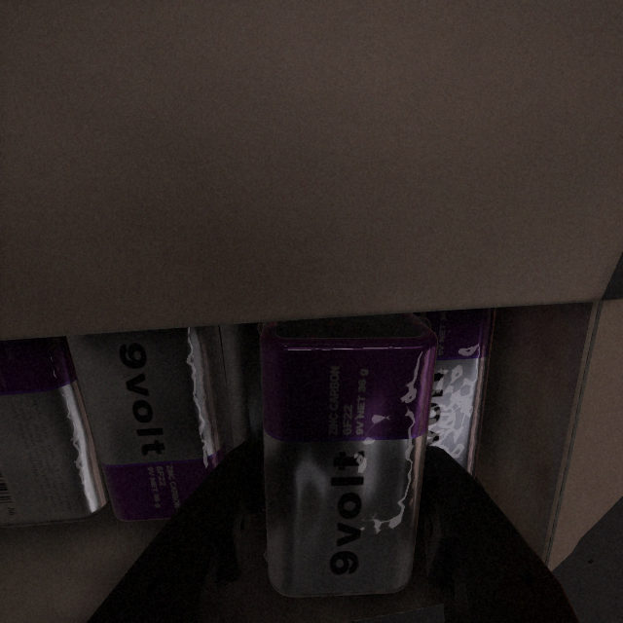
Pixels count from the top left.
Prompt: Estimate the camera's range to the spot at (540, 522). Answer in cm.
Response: The camera is 6.2 cm from the spot at (540, 522).

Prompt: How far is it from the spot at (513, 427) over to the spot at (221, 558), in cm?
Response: Around 5.5 cm.

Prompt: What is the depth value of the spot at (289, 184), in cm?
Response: The spot at (289, 184) sits about 3.6 cm away.

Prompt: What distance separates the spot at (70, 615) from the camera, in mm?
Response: Its depth is about 66 mm.

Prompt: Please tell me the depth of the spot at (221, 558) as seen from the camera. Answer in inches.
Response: It's roughly 2.0 in from the lens.

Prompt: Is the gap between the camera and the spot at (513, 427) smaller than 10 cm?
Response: yes

